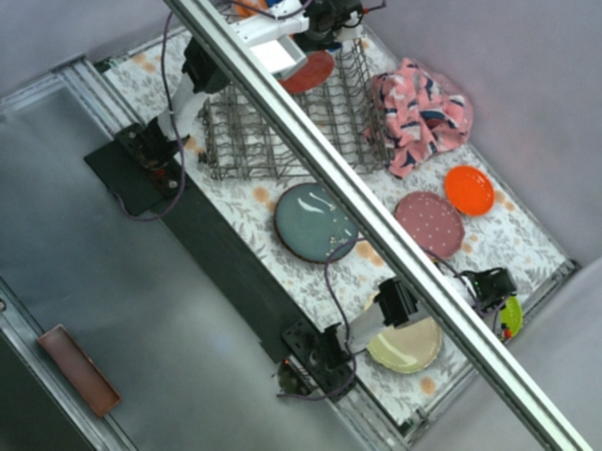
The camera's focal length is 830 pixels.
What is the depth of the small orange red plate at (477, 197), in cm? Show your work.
Real size ≈ 15.2 cm
Edges: (449, 170), (489, 210)
Apparent size = √((489 − 449)² + (210 − 170)²) = 57 px
Depth = focal length × real size ÷ apparent size = 830 × 15.2 ÷ 57 = 221.3 cm
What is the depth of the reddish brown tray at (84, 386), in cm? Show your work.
Real size ≈ 20.9 cm
Edges: (47, 332), (111, 409)
Apparent size = √((111 − 47)² + (409 − 332)²) = 100 px
Depth = focal length × real size ÷ apparent size = 830 × 20.9 ÷ 100 = 173.5 cm
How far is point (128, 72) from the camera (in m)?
2.029
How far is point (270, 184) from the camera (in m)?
2.049
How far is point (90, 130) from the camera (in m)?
1.933
